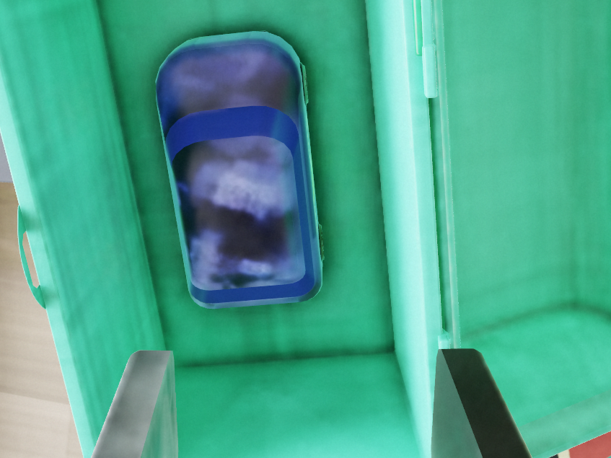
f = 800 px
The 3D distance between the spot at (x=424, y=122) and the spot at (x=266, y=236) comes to 0.056 metres.
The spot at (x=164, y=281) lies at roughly 0.226 metres from the camera.
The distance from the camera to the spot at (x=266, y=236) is 0.189 metres.
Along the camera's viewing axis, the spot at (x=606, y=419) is 0.198 metres out.
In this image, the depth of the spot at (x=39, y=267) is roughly 0.162 metres.
